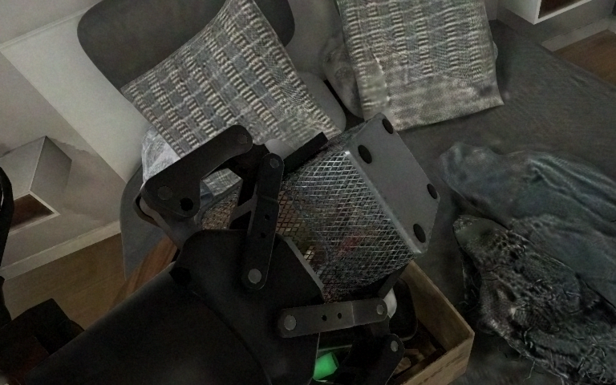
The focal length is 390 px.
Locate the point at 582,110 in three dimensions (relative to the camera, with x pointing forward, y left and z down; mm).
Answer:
(1138, -801, -240)

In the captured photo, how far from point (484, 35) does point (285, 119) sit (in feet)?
2.15

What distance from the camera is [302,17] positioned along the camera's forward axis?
1.34 m

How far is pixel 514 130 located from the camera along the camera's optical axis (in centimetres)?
115.0

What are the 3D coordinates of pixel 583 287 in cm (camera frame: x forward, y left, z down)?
(80.5, -56.8, 19.6)

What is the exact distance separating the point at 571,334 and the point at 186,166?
2.696 feet

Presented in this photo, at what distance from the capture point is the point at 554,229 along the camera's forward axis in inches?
34.12

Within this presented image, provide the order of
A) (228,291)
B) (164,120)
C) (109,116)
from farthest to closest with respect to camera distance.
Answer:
(109,116), (164,120), (228,291)

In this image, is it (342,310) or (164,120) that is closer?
(342,310)

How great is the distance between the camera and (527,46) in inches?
55.66

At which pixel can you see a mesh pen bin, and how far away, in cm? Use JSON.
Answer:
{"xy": [403, 173], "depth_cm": 21.9}

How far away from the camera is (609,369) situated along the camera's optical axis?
69.5 centimetres

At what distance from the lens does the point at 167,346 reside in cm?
12.5

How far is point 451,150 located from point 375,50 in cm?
37.3

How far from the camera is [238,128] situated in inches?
7.37

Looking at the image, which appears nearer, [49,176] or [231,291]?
[231,291]

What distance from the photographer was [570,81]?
1234 millimetres

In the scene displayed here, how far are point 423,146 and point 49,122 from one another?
1.39 metres
